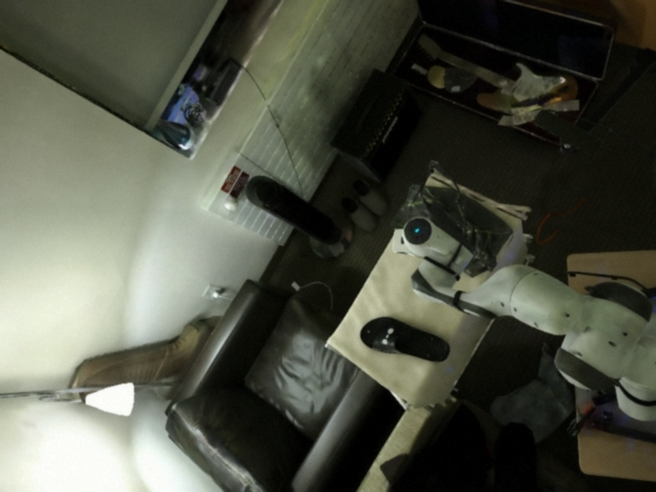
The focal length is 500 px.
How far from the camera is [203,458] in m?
2.108

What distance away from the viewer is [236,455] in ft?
6.901

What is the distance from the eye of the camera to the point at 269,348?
2.549m

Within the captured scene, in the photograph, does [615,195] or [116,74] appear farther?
[615,195]

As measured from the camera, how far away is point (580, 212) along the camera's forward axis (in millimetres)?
2481

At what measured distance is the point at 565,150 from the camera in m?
1.331

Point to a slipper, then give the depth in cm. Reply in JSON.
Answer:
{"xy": [360, 216], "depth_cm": 288.8}

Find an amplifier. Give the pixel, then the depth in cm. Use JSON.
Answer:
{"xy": [360, 138], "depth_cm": 262.1}

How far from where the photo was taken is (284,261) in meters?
3.102

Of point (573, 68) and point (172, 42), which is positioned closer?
point (172, 42)

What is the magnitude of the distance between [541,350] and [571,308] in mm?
1646

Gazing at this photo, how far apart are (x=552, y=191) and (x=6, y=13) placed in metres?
2.393

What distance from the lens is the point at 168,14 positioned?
1.799 meters

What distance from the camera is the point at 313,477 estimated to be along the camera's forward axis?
80.16 inches

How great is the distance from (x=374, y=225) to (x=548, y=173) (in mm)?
963

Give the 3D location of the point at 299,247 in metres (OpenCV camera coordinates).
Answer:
(-0.178, 0.008, 3.084)

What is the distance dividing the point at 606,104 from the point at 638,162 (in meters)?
1.364

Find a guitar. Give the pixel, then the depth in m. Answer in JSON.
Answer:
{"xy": [514, 92], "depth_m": 2.660}

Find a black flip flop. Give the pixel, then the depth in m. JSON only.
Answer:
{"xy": [392, 335], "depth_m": 1.600}

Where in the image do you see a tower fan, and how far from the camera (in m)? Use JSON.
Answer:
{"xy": [272, 196], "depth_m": 2.199}

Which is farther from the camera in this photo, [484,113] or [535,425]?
[484,113]

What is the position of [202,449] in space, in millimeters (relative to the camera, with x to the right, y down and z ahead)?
(-534, 869, 2120)
